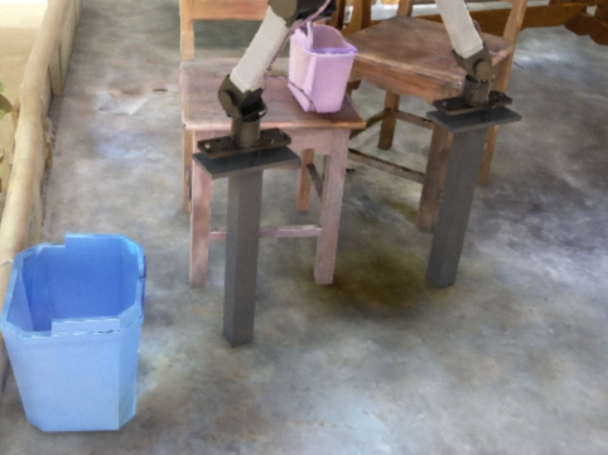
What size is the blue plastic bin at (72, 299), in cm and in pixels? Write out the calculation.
Actual size ≈ 42.7 cm
Opposite edges: (67, 430), (75, 233)
Apparent size = √((75 − 67)² + (430 − 233)²) = 197 px
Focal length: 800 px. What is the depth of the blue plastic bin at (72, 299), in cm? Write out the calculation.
Distance from the camera = focal length × actual size ÷ apparent size = 800 × 42.7 ÷ 197 = 173.4 cm
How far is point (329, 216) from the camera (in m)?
2.082
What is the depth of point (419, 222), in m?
2.451
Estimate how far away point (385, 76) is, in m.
2.333
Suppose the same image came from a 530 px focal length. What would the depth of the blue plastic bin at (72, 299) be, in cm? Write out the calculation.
Distance from the camera = focal length × actual size ÷ apparent size = 530 × 42.7 ÷ 197 = 114.9 cm
